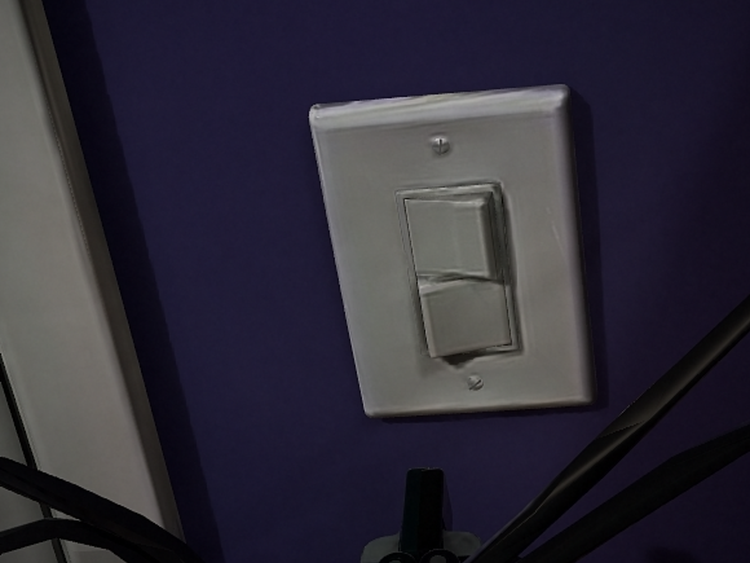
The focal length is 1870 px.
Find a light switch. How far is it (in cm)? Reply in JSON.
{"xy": [508, 132], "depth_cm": 57.5}
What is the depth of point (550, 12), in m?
0.561
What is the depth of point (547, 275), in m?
0.607
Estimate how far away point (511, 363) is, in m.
0.630
